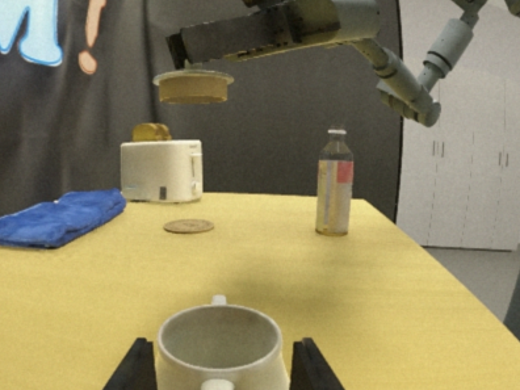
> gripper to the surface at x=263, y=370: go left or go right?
right
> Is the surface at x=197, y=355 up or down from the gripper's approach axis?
down
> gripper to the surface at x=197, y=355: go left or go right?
left
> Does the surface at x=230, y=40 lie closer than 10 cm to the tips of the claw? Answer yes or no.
no
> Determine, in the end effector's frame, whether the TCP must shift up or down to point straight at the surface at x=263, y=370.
down
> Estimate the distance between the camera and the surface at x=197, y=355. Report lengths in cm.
about 20.9 cm
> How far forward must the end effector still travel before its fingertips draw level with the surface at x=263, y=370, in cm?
about 2.0 cm
